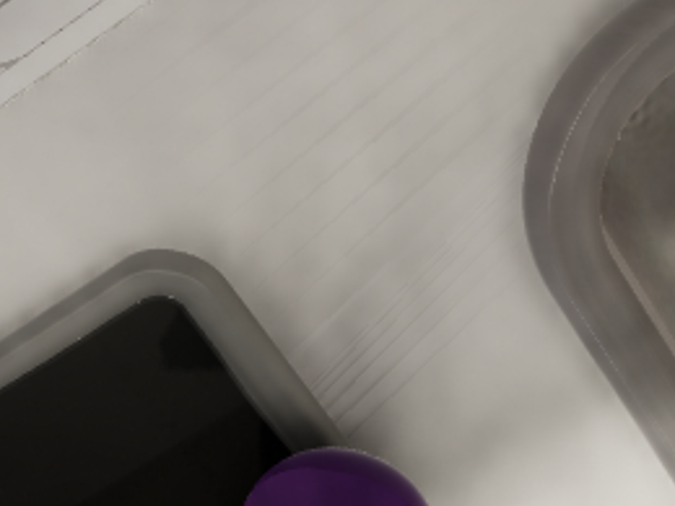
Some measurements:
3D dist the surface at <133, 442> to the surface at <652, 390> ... 10 centimeters
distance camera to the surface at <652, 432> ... 16 centimeters
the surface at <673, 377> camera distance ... 16 centimeters
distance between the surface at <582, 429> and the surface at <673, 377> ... 2 centimeters
